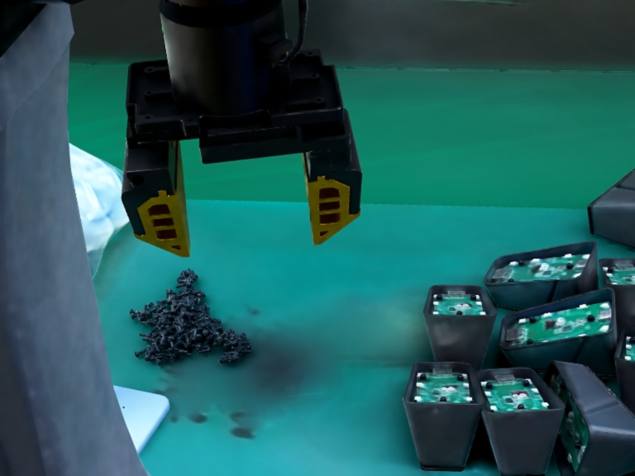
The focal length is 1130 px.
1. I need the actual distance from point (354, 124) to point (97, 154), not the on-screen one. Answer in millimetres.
It comes to 213 millimetres.
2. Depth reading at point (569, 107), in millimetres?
Estimated at 948 millimetres.
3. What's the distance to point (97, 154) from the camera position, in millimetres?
918 millimetres or so.
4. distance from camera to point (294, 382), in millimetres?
Looks like 671 millimetres.
